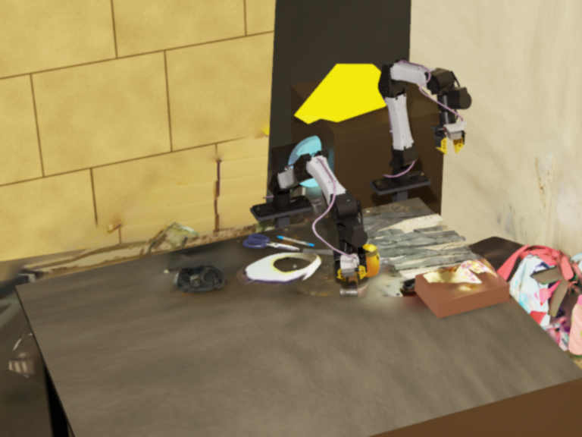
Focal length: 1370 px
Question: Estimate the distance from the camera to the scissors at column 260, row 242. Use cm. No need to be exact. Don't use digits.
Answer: four hundred sixty-five centimetres

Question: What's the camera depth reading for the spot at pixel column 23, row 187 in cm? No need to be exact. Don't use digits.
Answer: four hundred eighty centimetres

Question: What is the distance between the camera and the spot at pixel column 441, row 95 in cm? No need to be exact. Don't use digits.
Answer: four hundred sixty centimetres

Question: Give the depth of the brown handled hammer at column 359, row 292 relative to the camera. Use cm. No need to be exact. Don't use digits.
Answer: four hundred thirty-seven centimetres

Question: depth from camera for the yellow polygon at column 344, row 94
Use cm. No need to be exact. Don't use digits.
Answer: five hundred ten centimetres

